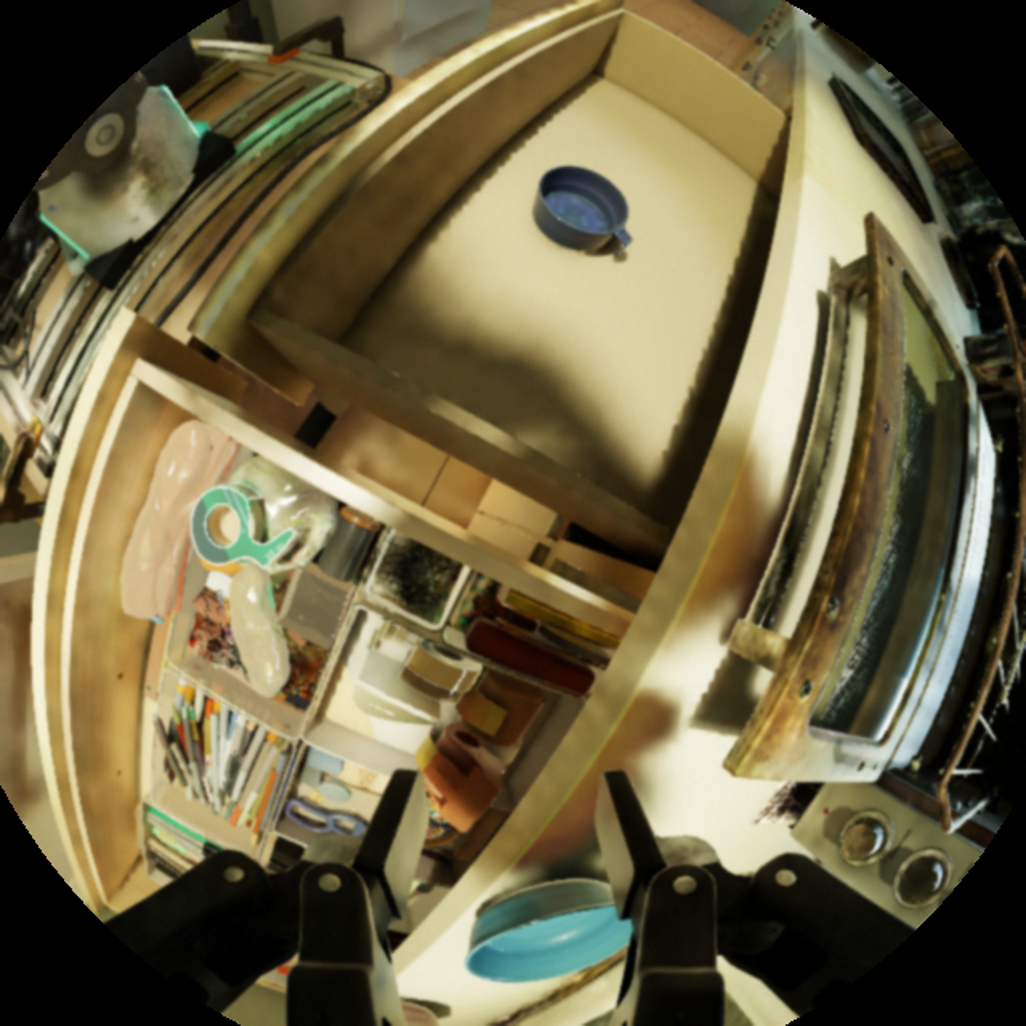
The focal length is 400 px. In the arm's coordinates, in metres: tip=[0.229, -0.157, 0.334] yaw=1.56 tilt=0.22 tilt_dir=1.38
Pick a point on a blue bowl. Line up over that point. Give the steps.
Blue bowl: at (521, 946)
Where the gripper would land: (450, 590)
Error right in the picture ≈ 0.021 m
Error up in the picture ≈ -0.241 m
Picture right, in the arm's axes = (cos(yaw), sin(yaw)) = (cos(1.56), sin(1.56)) = (0.011, 1.000)
Picture up, in the arm's axes = (-sin(yaw), cos(yaw)) = (-1.000, 0.011)
Move = error right × picture right + error up × picture up = 0.021 × (0.011, 1.000) + (-0.241) × (-1.000, 0.011) = (0.241, 0.018) m
New position = tip + move = (0.229, -0.157) + (0.241, 0.018) = (0.470, -0.139) m
Distance to move = √(0.241² + 0.018²) = 0.242 m
Already lined up (within 0.02 m)? 0.242 ≥ 0.02, so no
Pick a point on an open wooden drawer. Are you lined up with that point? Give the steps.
Open wooden drawer: at (74, 598)
Where the gripper would land: (450, 590)
Error right in the picture ≈ -0.302 m
Error up in the picture ≈ 0.009 m, after correcting for the viewing angle (in raw pixels, the point is below the landing spot)
Picture right, in the arm's axes = (cos(yaw), sin(yaw)) = (cos(1.56), sin(1.56)) = (0.011, 1.000)
Picture up, in the arm's axes = (-sin(yaw), cos(yaw)) = (-1.000, 0.011)
Move = error right × picture right + error up × picture up = -0.302 × (0.011, 1.000) + 0.009 × (-1.000, 0.011) = (-0.012, -0.302) m
New position = tip + move = (0.229, -0.157) + (-0.012, -0.302) = (0.217, -0.459) m
Distance to move = √((-0.012)² + (-0.302)²) = 0.302 m
Lined up (within 0.02 m)? 0.302 ≥ 0.02, so no
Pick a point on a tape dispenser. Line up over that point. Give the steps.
Tape dispenser: at (222, 528)
Where the gripper would land: (450, 590)
Error right in the picture ≈ -0.186 m
Error up in the picture ≈ 0.056 m
Picture right, in the arm's axes = (cos(yaw), sin(yaw)) = (cos(1.56), sin(1.56)) = (0.011, 1.000)
Picture up, in the arm's axes = (-sin(yaw), cos(yaw)) = (-1.000, 0.011)
Move = error right × picture right + error up × picture up = -0.186 × (0.011, 1.000) + 0.056 × (-1.000, 0.011) = (-0.058, -0.185) m
New position = tip + move = (0.229, -0.157) + (-0.058, -0.185) = (0.171, -0.342) m
Distance to move = √((-0.058)² + (-0.185)²) = 0.194 m
Already lined up (within 0.02 m)? 0.194 ≥ 0.02, so no
